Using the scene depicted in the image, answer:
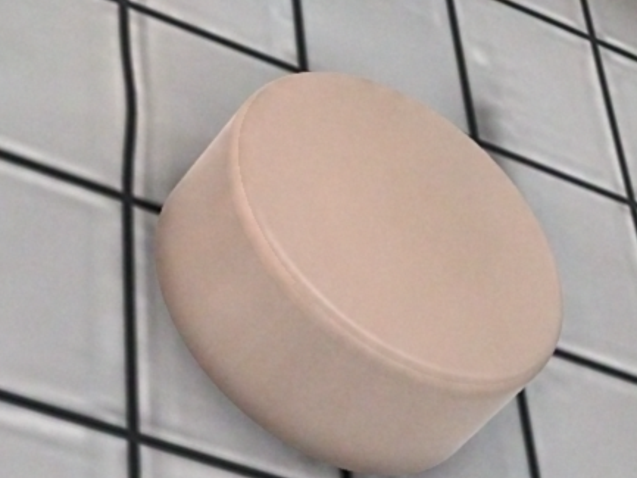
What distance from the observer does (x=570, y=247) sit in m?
0.422

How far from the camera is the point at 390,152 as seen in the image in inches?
14.36

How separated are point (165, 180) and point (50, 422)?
6.1 cm

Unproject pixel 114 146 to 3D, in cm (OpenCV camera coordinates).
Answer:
(-3.4, -1.5, 36.8)

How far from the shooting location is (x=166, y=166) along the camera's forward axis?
372 mm

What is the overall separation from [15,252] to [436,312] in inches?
2.57

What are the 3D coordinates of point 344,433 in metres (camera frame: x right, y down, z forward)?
(0.004, 0.030, 0.345)

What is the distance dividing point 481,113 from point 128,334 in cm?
11.7

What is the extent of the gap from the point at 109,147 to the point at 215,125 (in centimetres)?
2.5

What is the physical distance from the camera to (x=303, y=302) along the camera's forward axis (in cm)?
33.3

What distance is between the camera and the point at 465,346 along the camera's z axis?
0.344 meters

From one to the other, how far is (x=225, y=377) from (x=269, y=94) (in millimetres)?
46

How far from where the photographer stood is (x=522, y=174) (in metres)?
0.430

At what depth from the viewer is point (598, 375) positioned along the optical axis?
0.403 metres

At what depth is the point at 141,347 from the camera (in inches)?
13.50

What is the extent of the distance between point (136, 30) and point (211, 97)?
0.018 m

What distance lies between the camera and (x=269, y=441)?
13.62 inches

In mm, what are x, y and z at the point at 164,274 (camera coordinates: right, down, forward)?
(-24, 6, 353)
